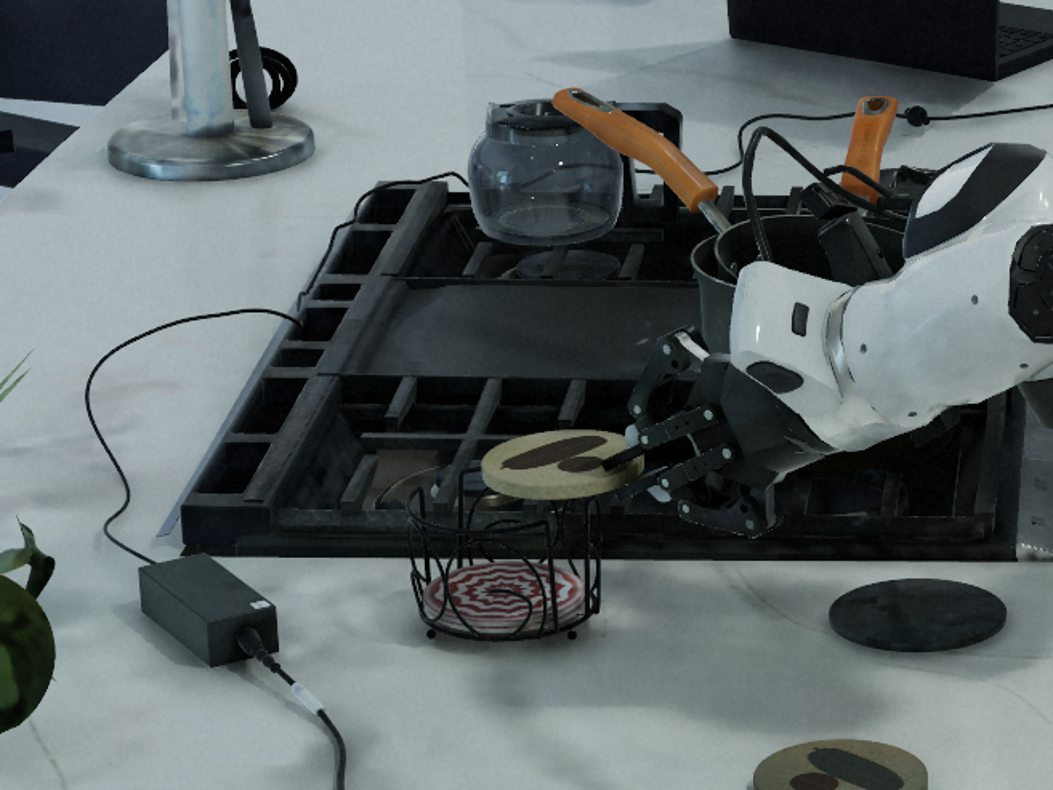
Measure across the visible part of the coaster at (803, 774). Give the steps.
Actual size ≈ 9.9 cm
Edge pixels: (753, 781), (927, 781)
Size in the image = 927 - 753 = 174 px
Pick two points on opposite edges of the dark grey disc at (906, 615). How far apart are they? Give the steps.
Actual size ≈ 11.0 cm
Edge pixels: (829, 615), (1006, 615)
Size in the image = 1006 - 829 = 177 px
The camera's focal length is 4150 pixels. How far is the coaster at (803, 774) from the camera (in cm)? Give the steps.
Distance = focal length × actual size / size in the image = 4150 × 9.9 / 174 = 236.1 cm
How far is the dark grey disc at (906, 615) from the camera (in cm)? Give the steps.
Distance = focal length × actual size / size in the image = 4150 × 11.0 / 177 = 257.9 cm
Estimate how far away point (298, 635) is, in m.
2.594
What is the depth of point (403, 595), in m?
2.654
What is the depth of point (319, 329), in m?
3.124
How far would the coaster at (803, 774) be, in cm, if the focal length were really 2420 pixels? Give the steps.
Distance = focal length × actual size / size in the image = 2420 × 9.9 / 174 = 137.7 cm
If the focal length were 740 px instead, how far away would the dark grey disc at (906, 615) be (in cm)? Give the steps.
Distance = focal length × actual size / size in the image = 740 × 11.0 / 177 = 46.0 cm
